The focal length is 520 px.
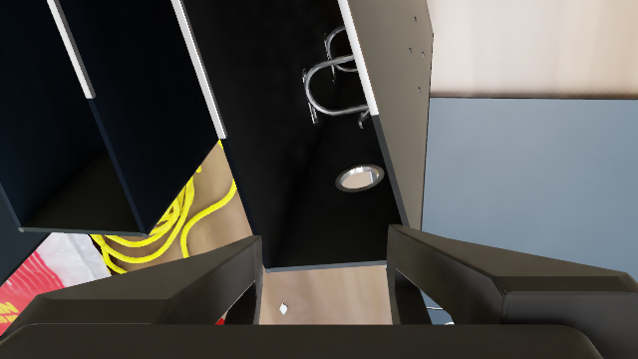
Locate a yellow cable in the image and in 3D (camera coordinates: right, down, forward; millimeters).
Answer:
(155,256), at (-209, 98, 667)

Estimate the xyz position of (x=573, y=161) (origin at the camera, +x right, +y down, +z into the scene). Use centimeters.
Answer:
(23.7, -1.7, 48.8)

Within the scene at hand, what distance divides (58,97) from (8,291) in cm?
55.0

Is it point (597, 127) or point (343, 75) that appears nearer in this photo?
point (343, 75)

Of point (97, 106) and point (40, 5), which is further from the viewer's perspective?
point (40, 5)

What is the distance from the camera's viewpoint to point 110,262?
693 millimetres

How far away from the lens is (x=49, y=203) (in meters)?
0.269

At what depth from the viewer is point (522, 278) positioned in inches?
2.52

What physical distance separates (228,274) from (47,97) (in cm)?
21.7

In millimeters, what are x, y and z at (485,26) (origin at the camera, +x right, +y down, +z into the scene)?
(143, -131, 450)

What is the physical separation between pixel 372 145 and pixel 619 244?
0.357 meters

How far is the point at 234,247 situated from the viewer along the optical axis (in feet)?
0.370

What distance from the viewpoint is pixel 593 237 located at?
0.528m

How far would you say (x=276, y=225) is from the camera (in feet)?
0.811

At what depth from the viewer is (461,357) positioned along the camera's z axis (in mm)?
57

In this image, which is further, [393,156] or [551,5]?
[551,5]

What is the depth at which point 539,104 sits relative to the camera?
46.5 cm

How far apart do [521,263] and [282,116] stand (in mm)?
203
